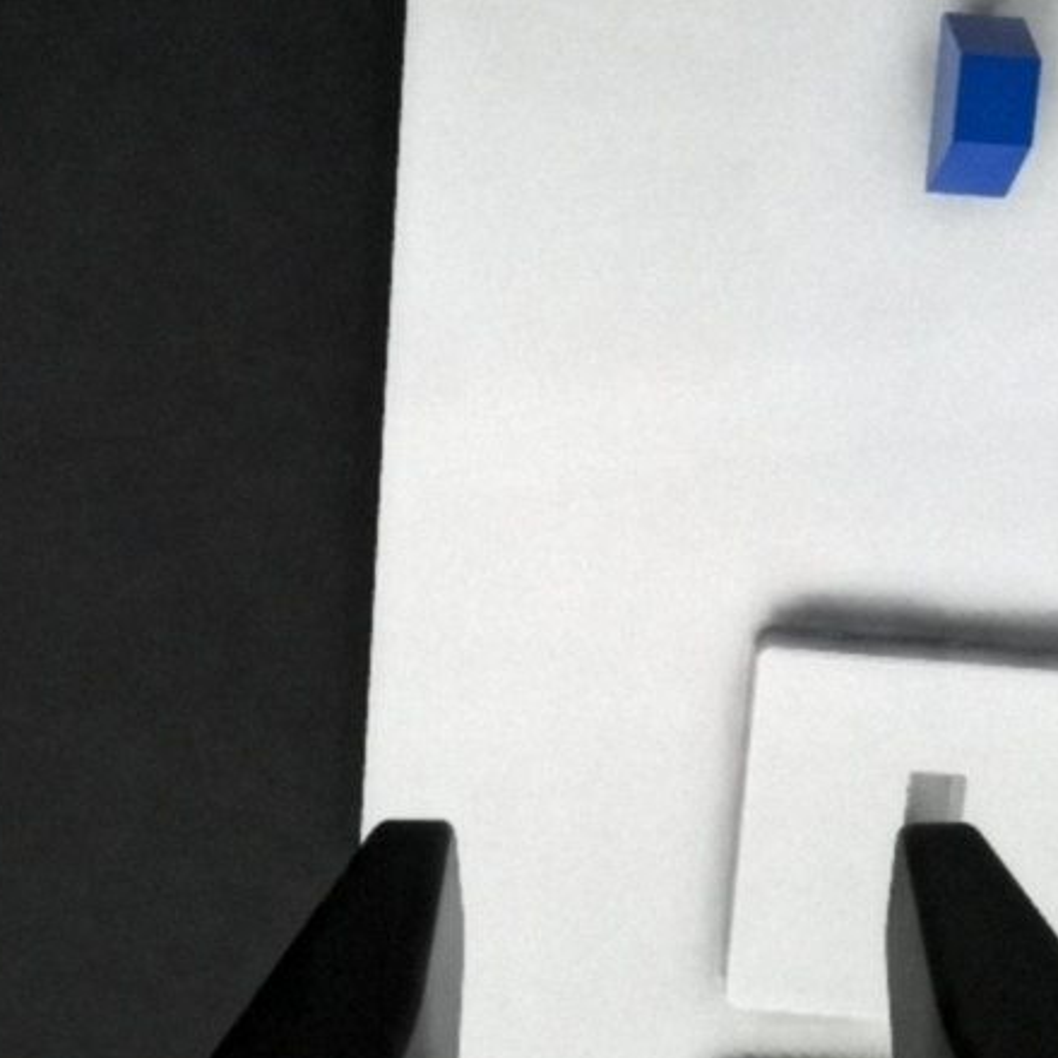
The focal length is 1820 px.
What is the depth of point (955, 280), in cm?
23.1
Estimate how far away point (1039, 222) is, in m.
0.229
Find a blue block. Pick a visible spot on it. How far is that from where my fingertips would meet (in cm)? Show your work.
Where the fingertips would meet: at (675, 882), depth ≈ 10.2 cm
Blue block: at (984, 80), depth ≈ 20.0 cm
Ahead = object depth - fingertip depth = 20.0 - 10.2 = 9.8 cm
Right of the fingertips ≈ 3.5 cm
Down from the fingertips ≈ -7.1 cm
Total distance = √(ahead² + right² + down²) = √(9.8² + 3.5² + (-7.1)²) = 12.6 cm
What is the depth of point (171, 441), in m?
0.242
